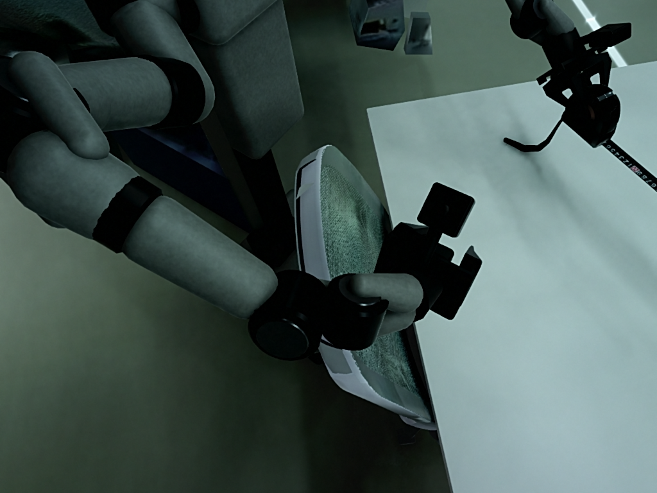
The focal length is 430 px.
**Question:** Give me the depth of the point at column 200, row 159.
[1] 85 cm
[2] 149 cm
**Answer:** [2] 149 cm

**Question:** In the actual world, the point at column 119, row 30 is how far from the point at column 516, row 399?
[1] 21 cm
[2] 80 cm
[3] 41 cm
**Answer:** [2] 80 cm

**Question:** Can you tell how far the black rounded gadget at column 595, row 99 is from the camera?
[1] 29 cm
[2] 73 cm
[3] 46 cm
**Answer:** [2] 73 cm

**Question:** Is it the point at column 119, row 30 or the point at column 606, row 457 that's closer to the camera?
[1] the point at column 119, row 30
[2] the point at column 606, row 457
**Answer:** [1] the point at column 119, row 30

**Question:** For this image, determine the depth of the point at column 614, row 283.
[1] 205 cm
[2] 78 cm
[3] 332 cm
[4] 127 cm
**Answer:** [2] 78 cm

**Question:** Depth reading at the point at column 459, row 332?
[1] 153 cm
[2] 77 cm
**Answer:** [2] 77 cm

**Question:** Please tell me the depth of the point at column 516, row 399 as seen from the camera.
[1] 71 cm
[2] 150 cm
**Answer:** [1] 71 cm

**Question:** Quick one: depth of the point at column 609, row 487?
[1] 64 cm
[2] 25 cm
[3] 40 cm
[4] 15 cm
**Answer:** [1] 64 cm

